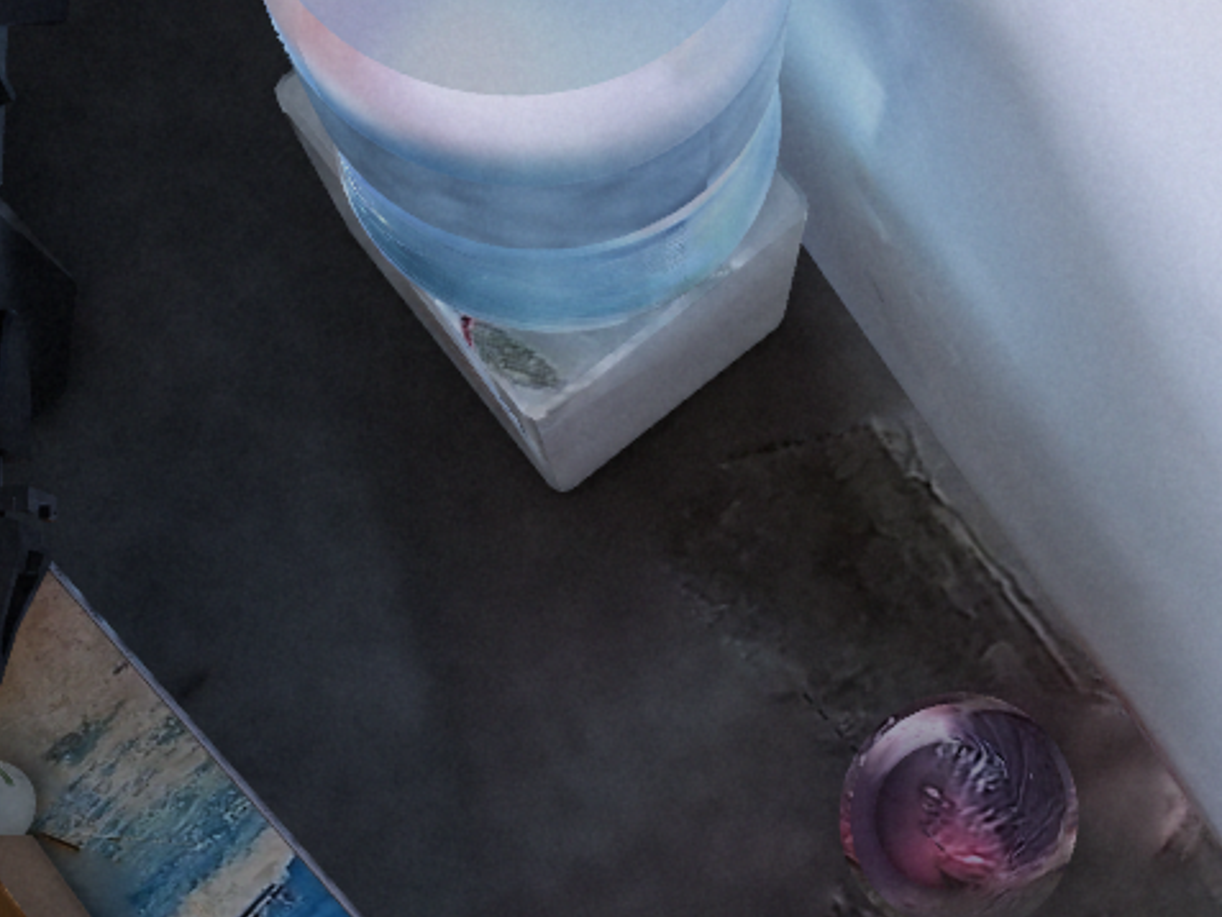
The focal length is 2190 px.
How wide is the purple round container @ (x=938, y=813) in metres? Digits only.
0.18
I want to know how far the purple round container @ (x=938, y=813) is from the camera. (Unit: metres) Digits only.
1.70
